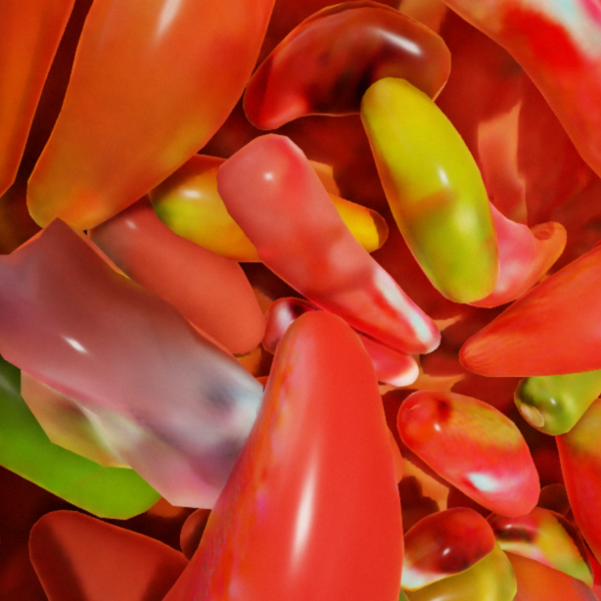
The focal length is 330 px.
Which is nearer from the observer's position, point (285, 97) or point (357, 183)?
point (285, 97)

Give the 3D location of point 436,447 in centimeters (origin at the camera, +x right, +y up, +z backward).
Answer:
(4.5, -4.9, -10.9)

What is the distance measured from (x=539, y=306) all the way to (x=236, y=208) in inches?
3.89

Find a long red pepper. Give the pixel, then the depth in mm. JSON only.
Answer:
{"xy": [306, 442], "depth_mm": 47}

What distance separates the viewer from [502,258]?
10.1 cm

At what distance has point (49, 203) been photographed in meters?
0.067

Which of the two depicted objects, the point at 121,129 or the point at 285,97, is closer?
the point at 121,129

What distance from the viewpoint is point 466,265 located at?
0.277 feet

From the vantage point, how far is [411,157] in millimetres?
81

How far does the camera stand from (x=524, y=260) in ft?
0.332

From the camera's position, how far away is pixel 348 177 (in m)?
0.120

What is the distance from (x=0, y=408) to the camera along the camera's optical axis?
0.202 feet

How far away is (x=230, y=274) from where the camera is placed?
3.62 inches

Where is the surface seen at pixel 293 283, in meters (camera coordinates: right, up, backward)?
(-0.002, 0.005, -0.097)

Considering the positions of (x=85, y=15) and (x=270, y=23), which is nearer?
(x=85, y=15)

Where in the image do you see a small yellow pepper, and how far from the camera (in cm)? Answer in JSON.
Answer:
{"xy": [204, 211], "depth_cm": 8.1}

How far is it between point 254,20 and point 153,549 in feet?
0.455

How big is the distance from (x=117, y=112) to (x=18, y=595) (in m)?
0.144

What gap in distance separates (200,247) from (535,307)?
105 mm

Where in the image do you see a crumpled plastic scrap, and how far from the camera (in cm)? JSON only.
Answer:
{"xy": [152, 392], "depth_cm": 4.9}
